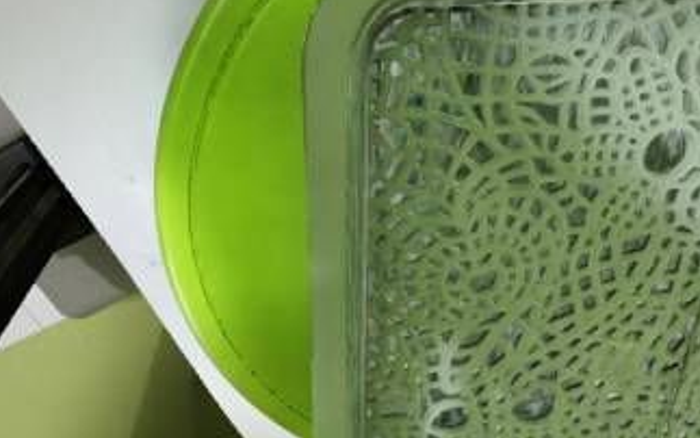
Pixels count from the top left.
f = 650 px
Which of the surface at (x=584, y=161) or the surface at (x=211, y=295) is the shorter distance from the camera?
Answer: The surface at (x=584, y=161)
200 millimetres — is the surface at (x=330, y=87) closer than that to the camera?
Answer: Yes
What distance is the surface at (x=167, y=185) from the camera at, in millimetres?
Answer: About 265 millimetres
